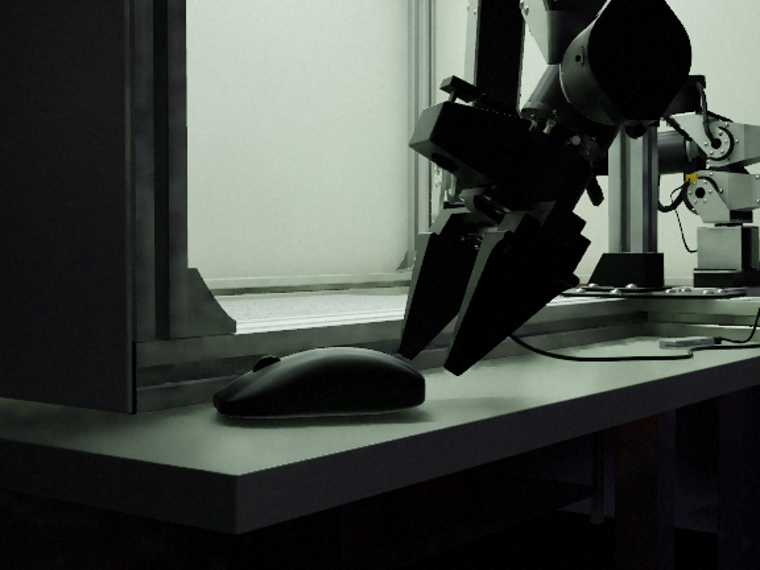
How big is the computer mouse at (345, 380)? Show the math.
Physical size ≈ 10.8 cm
Edges: (225, 386), (423, 377)
Apparent size = √((423 − 225)² + (386 − 377)²) = 198 px
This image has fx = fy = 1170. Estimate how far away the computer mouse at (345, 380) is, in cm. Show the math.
Distance = focal length × physical size / apparent size = 1170 × 10.8 / 198 = 63.8 cm
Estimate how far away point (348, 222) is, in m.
2.09
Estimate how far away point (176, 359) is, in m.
0.68
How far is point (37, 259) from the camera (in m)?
0.69
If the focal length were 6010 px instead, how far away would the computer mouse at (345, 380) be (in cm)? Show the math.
Distance = focal length × physical size / apparent size = 6010 × 10.8 / 198 = 327.8 cm
